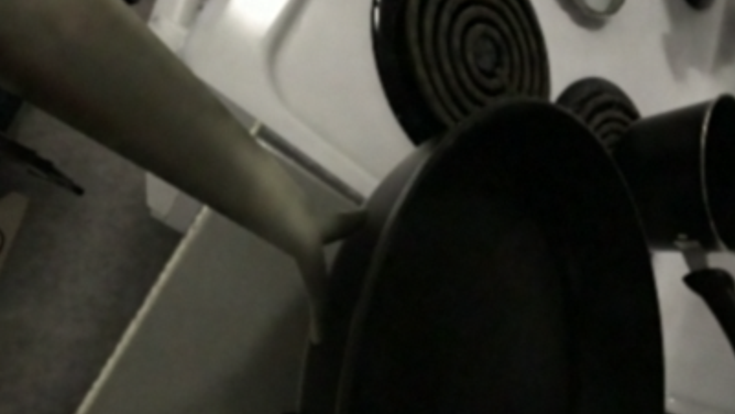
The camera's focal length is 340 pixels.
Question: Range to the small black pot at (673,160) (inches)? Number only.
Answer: 13.2

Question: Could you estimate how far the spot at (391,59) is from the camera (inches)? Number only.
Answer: 9.5

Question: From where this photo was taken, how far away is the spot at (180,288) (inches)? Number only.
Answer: 5.8

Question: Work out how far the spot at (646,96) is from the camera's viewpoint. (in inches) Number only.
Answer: 18.4

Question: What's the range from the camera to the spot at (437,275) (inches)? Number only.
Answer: 6.7

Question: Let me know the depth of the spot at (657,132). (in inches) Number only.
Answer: 14.0

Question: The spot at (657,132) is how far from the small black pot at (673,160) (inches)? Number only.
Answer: 1.3

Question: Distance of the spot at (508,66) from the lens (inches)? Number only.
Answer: 11.8

